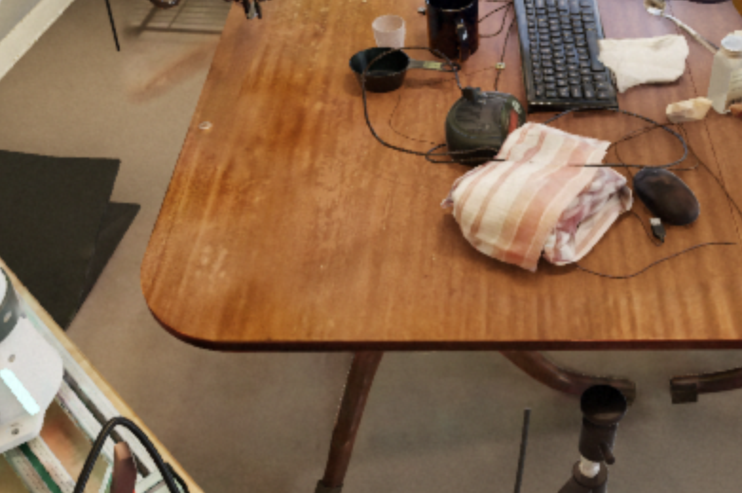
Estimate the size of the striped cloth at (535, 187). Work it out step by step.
True span ≈ 18.4 cm
Edges: (501, 147), (589, 250)
Apparent span = sqrt((589 - 501)^2 + (250 - 147)^2) = 135 px
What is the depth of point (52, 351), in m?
1.099
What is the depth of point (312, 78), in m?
1.555
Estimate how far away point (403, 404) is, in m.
2.061
